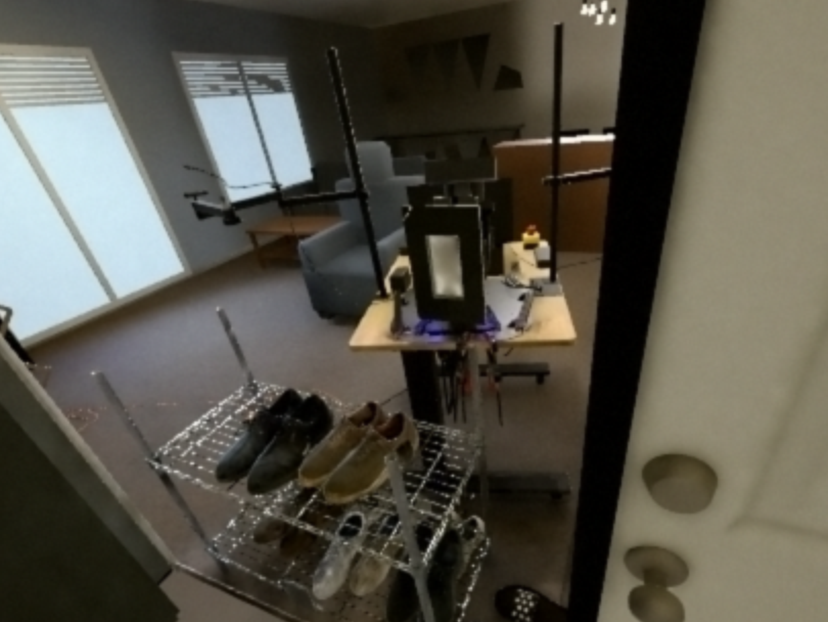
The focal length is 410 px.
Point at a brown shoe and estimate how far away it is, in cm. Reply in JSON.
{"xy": [350, 473], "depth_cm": 98.9}
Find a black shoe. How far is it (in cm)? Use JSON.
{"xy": [287, 447], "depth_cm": 107.2}
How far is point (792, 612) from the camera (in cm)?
41.8
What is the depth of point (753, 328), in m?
0.291
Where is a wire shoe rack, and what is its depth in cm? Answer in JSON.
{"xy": [416, 557], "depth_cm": 82.2}
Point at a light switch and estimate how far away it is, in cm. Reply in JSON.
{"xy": [461, 269], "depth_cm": 42.1}
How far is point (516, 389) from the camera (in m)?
2.235
